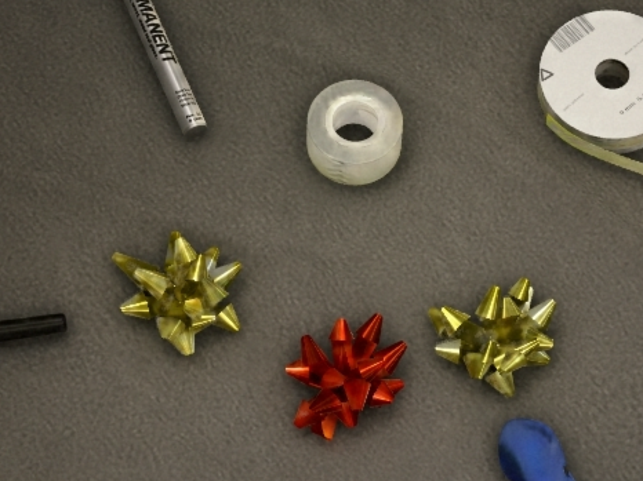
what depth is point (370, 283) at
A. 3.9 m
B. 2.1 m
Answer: B.
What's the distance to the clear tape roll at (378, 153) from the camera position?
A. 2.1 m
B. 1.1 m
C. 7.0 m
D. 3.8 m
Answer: A.
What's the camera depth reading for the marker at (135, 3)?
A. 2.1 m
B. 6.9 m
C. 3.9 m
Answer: A.
